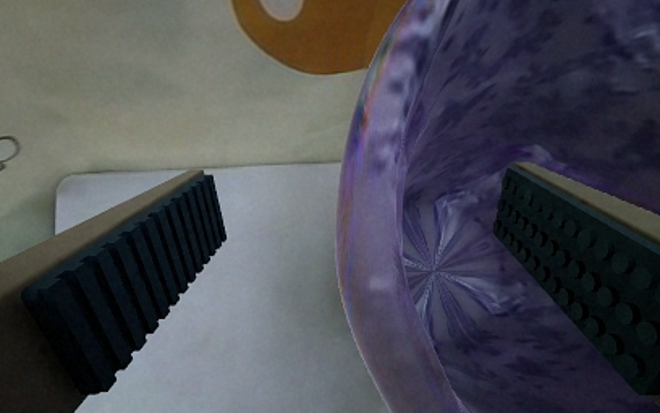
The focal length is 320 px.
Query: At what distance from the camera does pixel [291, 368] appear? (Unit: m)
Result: 0.35
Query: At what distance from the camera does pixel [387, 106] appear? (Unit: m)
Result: 0.10
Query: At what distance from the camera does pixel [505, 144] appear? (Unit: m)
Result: 0.27
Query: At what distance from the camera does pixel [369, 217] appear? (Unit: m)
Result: 0.09
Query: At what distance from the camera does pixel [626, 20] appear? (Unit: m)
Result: 0.16
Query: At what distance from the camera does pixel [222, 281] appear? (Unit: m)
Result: 0.37
